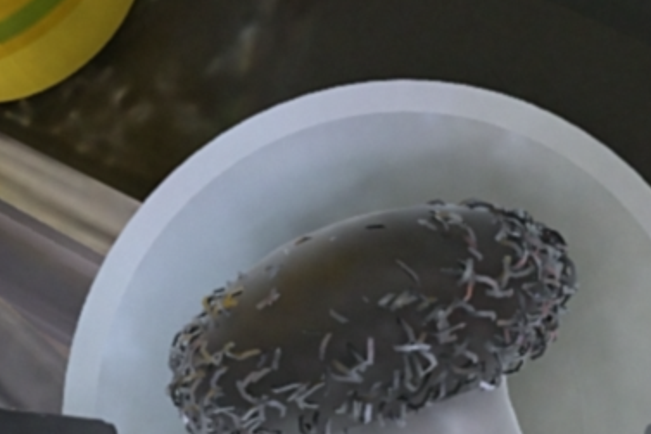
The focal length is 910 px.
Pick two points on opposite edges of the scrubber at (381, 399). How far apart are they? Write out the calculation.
Actual size ≈ 4.9 cm
Edges: (172, 379), (514, 412)
Apparent size = √((514 - 172)² + (412 - 379)²) = 344 px
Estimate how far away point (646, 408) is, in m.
0.140
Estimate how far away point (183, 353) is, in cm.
12.3
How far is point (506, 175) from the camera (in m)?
0.141
